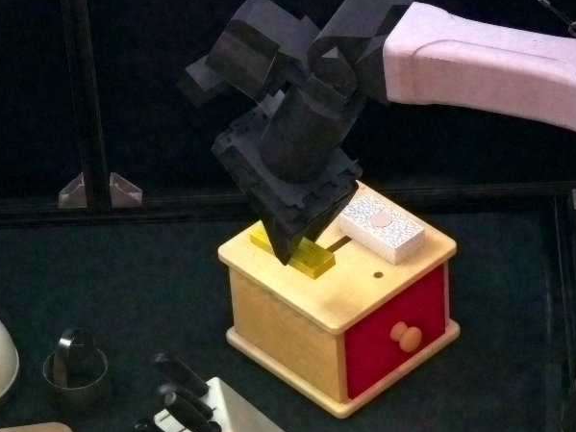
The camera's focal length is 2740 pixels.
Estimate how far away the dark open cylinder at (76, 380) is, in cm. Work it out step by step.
Real span ≈ 8.2 cm
Endpoints: (70, 326), (81, 416)
Span in the image = √((81 − 70)² + (416 − 326)²) = 91 px
Depth = focal length × real span ÷ span in the image = 2740 × 8.2 ÷ 91 = 246.9 cm
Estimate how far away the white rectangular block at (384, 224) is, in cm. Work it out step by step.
Real span ≈ 4.2 cm
Endpoints: (369, 250), (394, 209)
Span in the image = √((394 − 369)² + (250 − 209)²) = 48 px
Depth = focal length × real span ÷ span in the image = 2740 × 4.2 ÷ 48 = 239.8 cm
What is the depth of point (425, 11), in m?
2.05
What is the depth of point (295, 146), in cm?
213.0
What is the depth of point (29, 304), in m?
2.49
